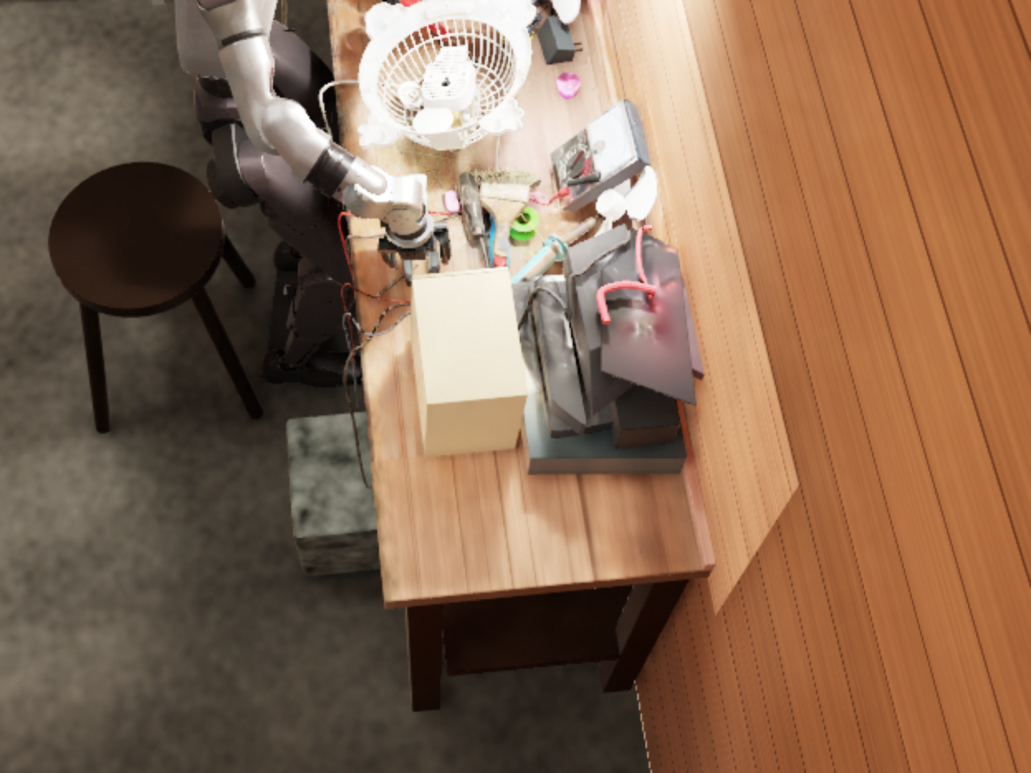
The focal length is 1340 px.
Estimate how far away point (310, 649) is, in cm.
243.4
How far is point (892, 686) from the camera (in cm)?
116.0
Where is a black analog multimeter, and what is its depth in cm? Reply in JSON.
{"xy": [614, 141], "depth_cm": 190.1}
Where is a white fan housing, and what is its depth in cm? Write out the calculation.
Pixel: (493, 12)
Edges: (360, 66), (527, 69)
Apparent size = √((527 − 360)² + (69 − 66)²) = 167 px
Actual size ≈ 25.7 cm
Distance from the camera = focal length × actual size / apparent size = 1340 × 25.7 / 167 = 206.2 cm
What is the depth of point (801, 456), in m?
1.346
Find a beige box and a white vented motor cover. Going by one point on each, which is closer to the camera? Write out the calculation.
Beige box: at (485, 408), depth ≈ 170.0 cm
White vented motor cover: at (441, 106), depth ≈ 199.0 cm
Comparison: 170.0 < 199.0
Closer to the camera: beige box
